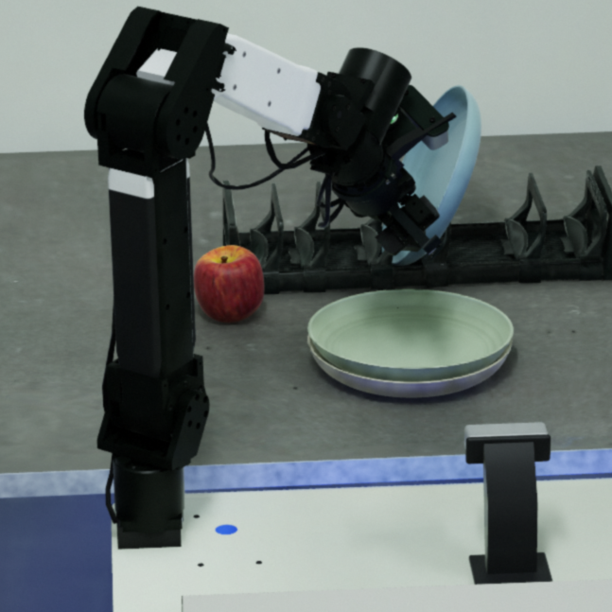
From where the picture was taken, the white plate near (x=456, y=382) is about 3.12 m away.
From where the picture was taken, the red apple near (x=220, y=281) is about 3.26 m away.
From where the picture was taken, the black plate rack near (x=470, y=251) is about 3.43 m away.
